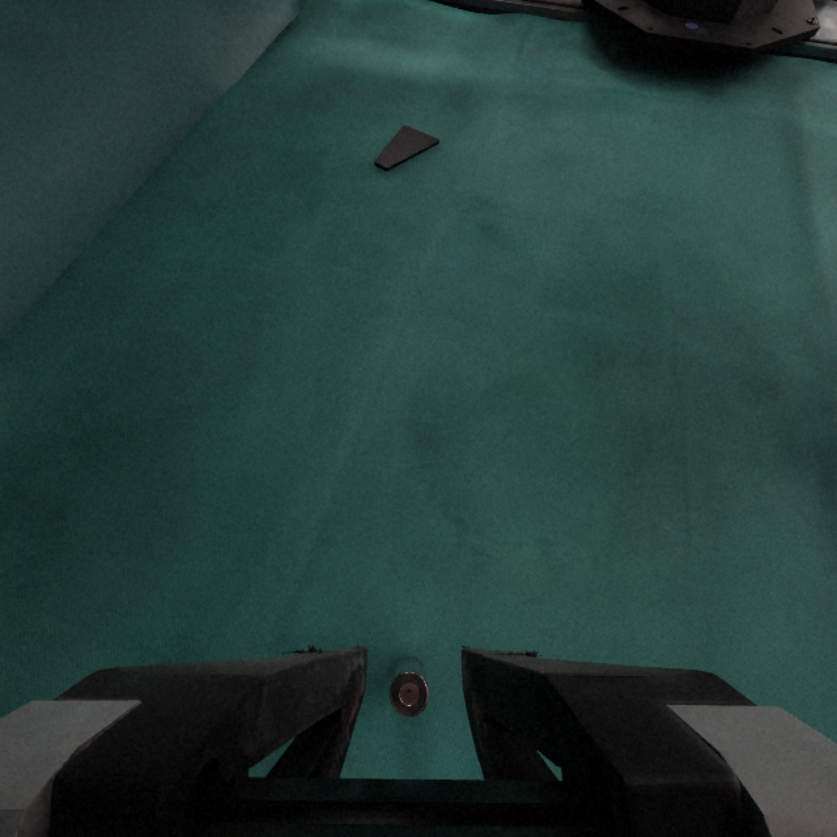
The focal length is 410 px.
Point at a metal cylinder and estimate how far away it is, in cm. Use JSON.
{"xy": [408, 687], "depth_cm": 12.7}
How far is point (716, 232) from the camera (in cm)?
28.5
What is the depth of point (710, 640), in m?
0.18
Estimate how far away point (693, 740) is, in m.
0.04
